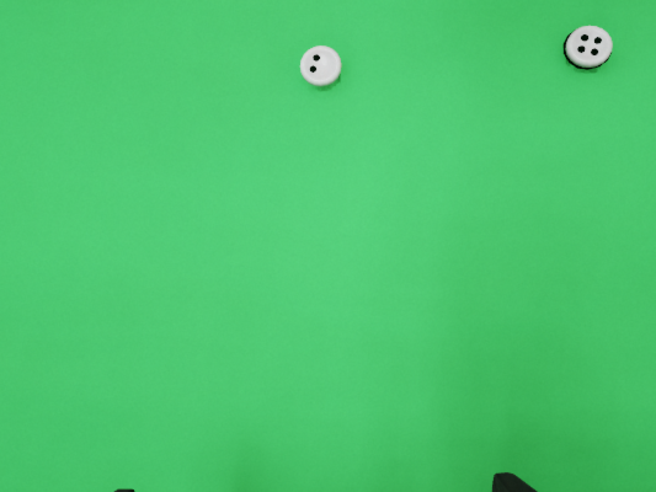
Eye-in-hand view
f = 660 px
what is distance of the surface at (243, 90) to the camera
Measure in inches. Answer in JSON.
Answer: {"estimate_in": 6.4}
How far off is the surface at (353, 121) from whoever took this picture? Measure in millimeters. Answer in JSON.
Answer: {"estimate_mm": 160}
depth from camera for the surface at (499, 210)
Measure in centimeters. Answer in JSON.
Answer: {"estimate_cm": 15.3}
